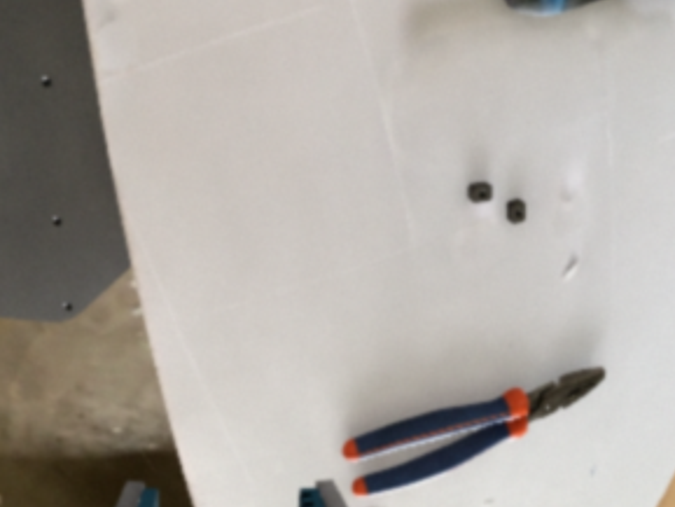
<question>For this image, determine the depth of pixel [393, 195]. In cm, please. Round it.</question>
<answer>29</answer>
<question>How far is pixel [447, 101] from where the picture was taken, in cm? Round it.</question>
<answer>27</answer>
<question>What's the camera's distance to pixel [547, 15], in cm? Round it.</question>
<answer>26</answer>
